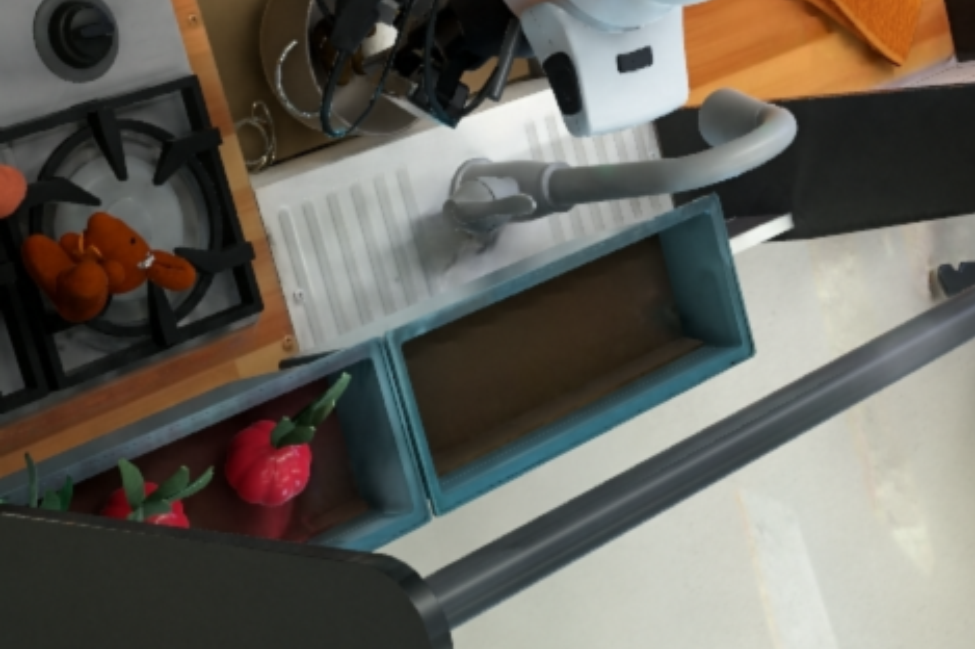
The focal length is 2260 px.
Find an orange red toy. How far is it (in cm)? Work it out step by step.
Location: (82, 267)
Edge pixels: (93, 214), (117, 294)
Span in pixels = √((117 - 93)² + (294 - 214)²) = 84 px
True span ≈ 4.5 cm
Depth = focal length · true span / span in pixels = 2260 · 4.5 / 84 = 121.1 cm
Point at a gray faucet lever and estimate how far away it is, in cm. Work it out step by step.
Location: (475, 196)
Edge pixels: (444, 222), (519, 187)
Span in pixels = √((519 - 444)² + (222 - 187)²) = 83 px
True span ≈ 5.1 cm
Depth = focal length · true span / span in pixels = 2260 · 5.1 / 83 = 138.9 cm
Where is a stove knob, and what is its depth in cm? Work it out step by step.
Location: (84, 46)
Edge pixels: (50, 19), (110, 49)
Span in pixels = √((110 - 50)² + (49 - 19)²) = 67 px
True span ≈ 3.4 cm
Depth = focal length · true span / span in pixels = 2260 · 3.4 / 67 = 114.7 cm
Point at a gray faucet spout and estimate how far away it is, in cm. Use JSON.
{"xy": [753, 123], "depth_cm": 132.8}
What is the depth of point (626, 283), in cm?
131.9
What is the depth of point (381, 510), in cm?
116.0
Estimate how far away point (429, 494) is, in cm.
115.4
